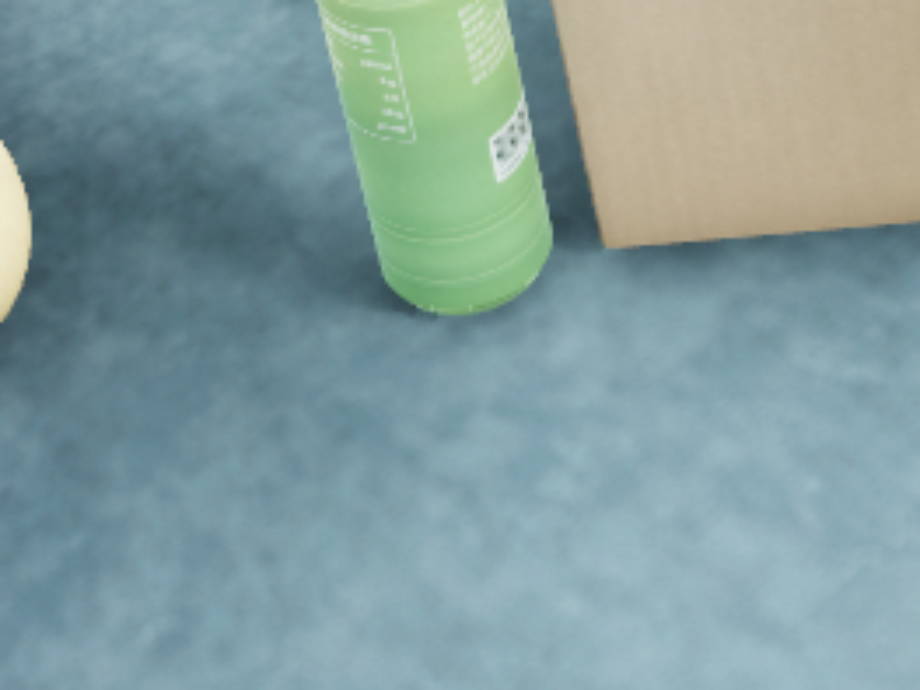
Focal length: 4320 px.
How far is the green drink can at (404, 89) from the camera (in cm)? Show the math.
Physical size ~ 5.4 cm
Edge pixels: (343, 102), (516, 66)
Apparent size = sqrt((516 - 343)**2 + (102 - 66)**2) = 177 px
Distance from the camera = focal length * physical size / apparent size = 4320 * 5.4 / 177 = 131.8 cm
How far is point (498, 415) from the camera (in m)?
1.322
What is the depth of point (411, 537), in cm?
128.7
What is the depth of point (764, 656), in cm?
123.6
